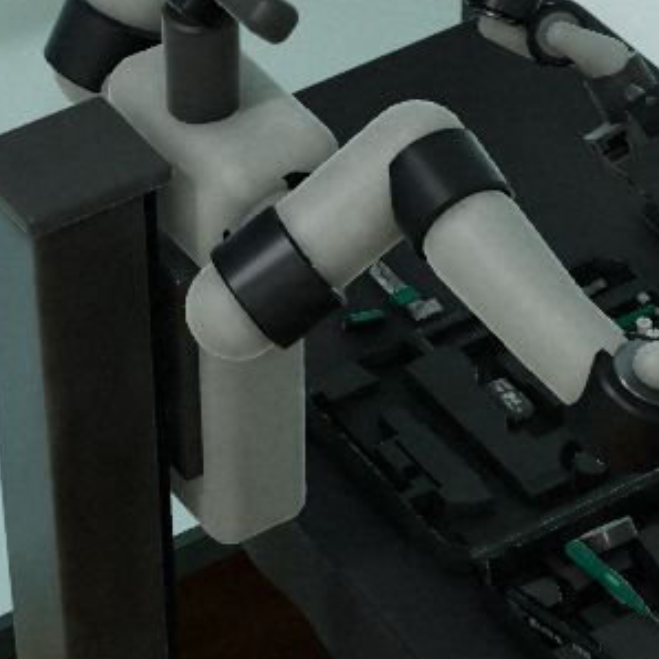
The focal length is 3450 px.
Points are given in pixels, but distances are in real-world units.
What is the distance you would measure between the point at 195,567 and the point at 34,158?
4.750ft

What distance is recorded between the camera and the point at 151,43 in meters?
2.787

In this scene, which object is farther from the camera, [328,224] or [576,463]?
[576,463]

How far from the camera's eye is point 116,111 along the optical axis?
2696 millimetres

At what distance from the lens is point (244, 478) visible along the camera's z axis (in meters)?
2.861

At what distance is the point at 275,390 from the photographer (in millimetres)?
2820

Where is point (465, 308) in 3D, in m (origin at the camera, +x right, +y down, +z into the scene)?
(0.129, -0.020, 3.264)

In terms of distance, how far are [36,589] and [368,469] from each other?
1.084 ft

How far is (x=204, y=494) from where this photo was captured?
2.884 metres

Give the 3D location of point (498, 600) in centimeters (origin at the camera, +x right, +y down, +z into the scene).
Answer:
(14.4, 23.0, 293.4)

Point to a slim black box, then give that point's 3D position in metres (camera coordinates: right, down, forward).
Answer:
[556,629], at (0.191, 0.252, 2.904)

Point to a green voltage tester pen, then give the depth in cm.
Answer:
(607, 582), 293.7 cm

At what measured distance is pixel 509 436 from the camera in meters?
3.085

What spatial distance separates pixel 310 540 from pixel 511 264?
570mm

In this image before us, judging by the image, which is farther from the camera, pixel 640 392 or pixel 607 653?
pixel 607 653

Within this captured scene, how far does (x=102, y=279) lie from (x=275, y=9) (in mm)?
266

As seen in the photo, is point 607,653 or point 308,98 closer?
point 607,653

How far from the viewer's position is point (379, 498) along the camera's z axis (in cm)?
306.2

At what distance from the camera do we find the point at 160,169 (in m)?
2.644
